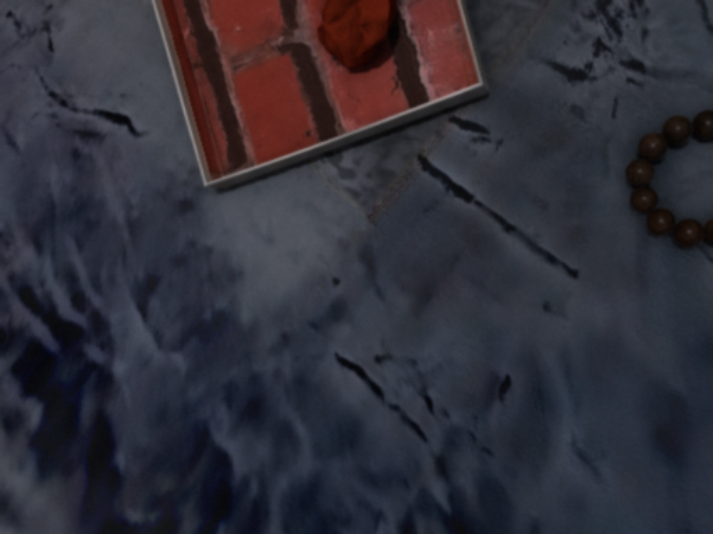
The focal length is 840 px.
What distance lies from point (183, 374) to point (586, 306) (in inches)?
13.68

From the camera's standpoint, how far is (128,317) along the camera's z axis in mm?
751

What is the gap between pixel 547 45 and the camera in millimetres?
634

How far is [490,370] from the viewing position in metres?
0.654

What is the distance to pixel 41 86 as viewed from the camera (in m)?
0.771

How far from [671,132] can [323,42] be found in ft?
0.888

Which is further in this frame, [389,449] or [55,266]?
[55,266]

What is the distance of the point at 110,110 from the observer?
74.8 cm

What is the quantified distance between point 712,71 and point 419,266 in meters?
0.255

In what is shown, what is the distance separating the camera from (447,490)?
0.665 metres

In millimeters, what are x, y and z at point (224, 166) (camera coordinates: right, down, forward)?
(-112, -86, 715)

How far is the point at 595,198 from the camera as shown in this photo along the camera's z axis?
62.5cm

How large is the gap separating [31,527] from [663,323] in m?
0.585

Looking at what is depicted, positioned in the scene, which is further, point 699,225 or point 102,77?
point 102,77

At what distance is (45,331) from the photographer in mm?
776

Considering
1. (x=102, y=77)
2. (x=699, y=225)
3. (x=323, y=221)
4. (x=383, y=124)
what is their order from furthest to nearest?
(x=102, y=77)
(x=323, y=221)
(x=383, y=124)
(x=699, y=225)

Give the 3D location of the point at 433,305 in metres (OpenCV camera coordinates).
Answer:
(0.061, 0.030, 0.668)
